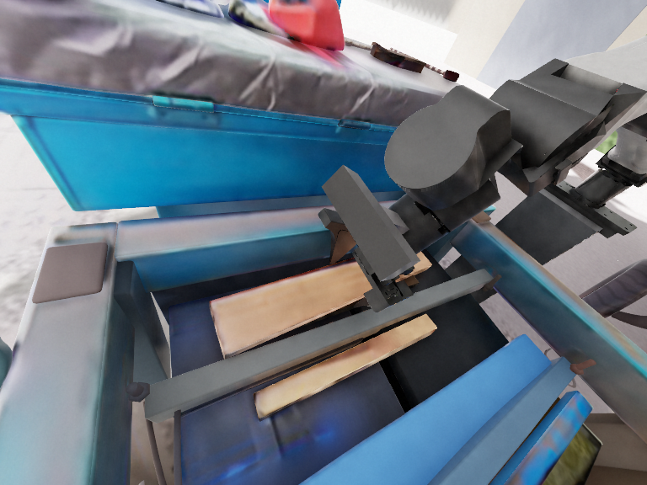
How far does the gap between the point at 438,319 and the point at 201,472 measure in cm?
34.7

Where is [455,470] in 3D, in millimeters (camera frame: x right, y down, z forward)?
(125, 216, 218)

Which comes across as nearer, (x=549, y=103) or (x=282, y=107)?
(x=549, y=103)

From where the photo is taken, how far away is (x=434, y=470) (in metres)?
0.23

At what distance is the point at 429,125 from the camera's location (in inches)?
5.94

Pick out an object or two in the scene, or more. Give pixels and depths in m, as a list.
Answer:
- narrow wooden strip (338, 365): 0.266 m
- wide wooden board (282, 297): 0.284 m

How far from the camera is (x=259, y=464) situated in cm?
21.2

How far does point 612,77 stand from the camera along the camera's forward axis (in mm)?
165

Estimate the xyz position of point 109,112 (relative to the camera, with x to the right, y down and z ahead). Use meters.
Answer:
(-0.194, -0.118, 0.208)

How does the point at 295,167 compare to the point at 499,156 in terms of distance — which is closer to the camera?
the point at 499,156

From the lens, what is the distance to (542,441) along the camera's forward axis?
0.892ft

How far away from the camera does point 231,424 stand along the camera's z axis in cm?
22.6

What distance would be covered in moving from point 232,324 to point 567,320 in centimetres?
48.4

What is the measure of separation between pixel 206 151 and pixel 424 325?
0.36 m

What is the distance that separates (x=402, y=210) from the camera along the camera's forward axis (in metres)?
0.22

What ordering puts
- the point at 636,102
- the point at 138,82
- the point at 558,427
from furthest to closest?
the point at 558,427
the point at 138,82
the point at 636,102

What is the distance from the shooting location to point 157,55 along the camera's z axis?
189 millimetres

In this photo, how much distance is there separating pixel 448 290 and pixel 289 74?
0.38 metres
